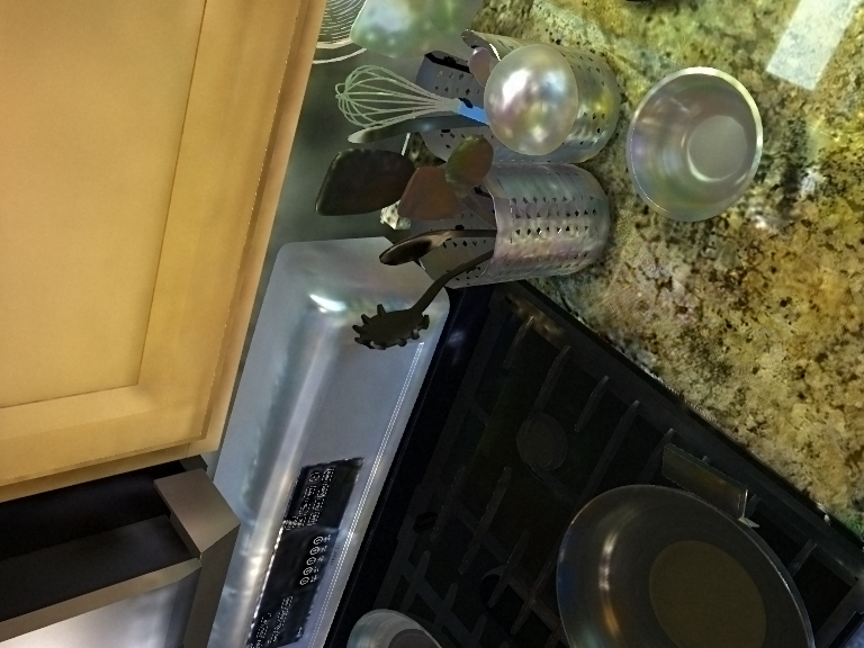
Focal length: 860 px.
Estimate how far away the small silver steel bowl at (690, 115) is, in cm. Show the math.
Real size ≈ 13.5 cm
Edges: (659, 213), (728, 75)
Apparent size = sqrt((728 - 659)^2 + (213 - 75)^2) = 154 px
Depth = focal length * real size / apparent size = 860 * 13.5 / 154 = 75.4 cm
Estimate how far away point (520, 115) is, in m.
0.67
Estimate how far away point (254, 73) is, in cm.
42.3
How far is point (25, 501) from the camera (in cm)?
51.5
